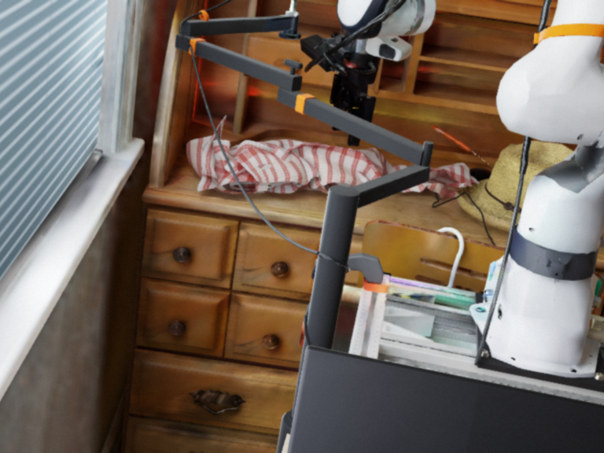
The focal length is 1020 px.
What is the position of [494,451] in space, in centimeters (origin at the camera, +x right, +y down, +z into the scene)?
(15.8, 18.5, 84.2)

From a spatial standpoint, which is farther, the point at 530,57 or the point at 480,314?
the point at 480,314

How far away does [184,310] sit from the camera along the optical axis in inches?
77.12

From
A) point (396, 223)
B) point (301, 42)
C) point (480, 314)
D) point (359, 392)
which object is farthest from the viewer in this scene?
point (301, 42)

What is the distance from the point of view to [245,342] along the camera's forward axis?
198.1 cm

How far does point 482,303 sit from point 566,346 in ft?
0.587

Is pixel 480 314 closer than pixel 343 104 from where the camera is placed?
Yes

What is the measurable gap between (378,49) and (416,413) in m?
1.076

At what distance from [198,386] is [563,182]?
3.061 ft

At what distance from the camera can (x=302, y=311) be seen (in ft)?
6.421

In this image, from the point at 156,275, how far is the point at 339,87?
1.642 ft

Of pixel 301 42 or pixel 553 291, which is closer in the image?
pixel 553 291

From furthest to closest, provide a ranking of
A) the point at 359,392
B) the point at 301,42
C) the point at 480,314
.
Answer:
the point at 301,42, the point at 480,314, the point at 359,392

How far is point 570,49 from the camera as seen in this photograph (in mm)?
1308

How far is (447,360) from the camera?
1.358 m

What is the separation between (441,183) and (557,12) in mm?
754

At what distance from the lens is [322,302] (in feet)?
3.725

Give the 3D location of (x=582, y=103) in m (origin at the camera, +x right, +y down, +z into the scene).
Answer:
(0.356, -0.156, 1.305)

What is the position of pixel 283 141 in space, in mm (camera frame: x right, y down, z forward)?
(-37, -170, 2054)

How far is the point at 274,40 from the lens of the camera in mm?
2100

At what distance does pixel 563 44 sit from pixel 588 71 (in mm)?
48

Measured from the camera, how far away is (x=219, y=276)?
192.6 cm

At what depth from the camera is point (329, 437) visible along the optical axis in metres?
0.856
